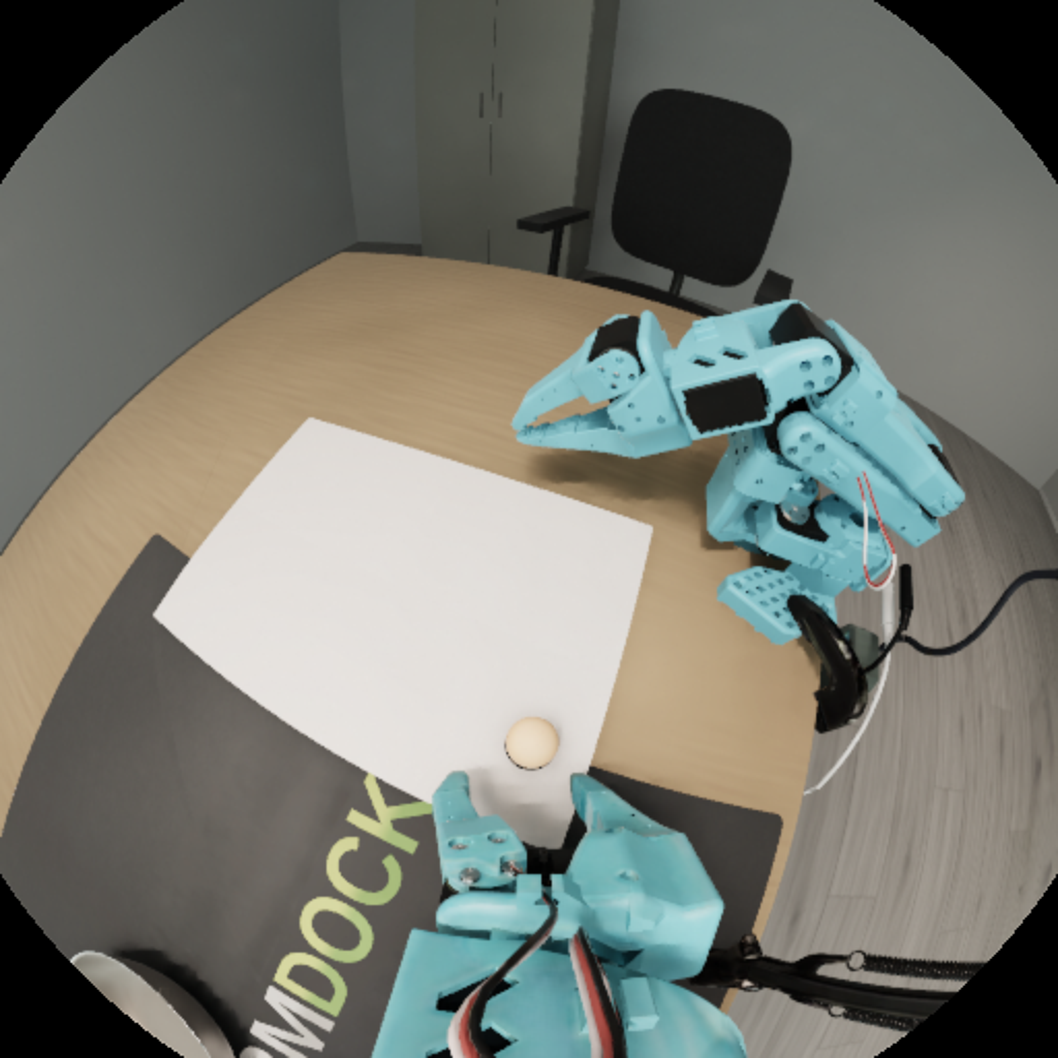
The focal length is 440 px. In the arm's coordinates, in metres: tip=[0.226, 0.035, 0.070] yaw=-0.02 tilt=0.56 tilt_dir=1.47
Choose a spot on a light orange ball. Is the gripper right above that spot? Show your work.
Light orange ball: pixel (532, 755)
Where the gripper would land: (529, 781)
Error right in the image ≈ 0.001 m
Error up in the image ≈ 0.011 m
Image right, in the arm's axes = (cos(yaw), sin(yaw)) = (cos(-0.02), sin(-0.02)) = (1.000, -0.020)
Image up, in the arm's axes = (-sin(yaw), cos(yaw)) = (0.020, 1.000)
Move = error right × image right + error up × image up = 0.001 × (1.000, -0.020) + 0.011 × (0.020, 1.000) = (0.001, 0.011) m
Target = tip + move = (0.226, 0.035) + (0.001, 0.011) = (0.227, 0.046) m
Length of the move = √(0.001² + 0.011²) = 0.011 m
Lined up (within 0.02 m)? 0.011 < 0.02, so yes
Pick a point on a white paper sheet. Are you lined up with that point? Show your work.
White paper sheet: pixel (486, 623)
Where the gripper would land: (529, 781)
Error right in the image ≈ -0.024 m
Error up in the image ≈ 0.089 m
Image right, in the arm's axes = (cos(yaw), sin(yaw)) = (cos(-0.02), sin(-0.02)) = (1.000, -0.020)
Image up, in the arm's axes = (-sin(yaw), cos(yaw)) = (0.020, 1.000)
Move = error right × image right + error up × image up = -0.024 × (1.000, -0.020) + 0.089 × (0.020, 1.000) = (-0.022, 0.089) m
Target = tip + move = (0.226, 0.035) + (-0.022, 0.089) = (0.204, 0.124) m
Length of the move = √((-0.022)² + 0.089²) = 0.092 m
Lined up (within 0.02 m)? 0.092 ≥ 0.02, so no
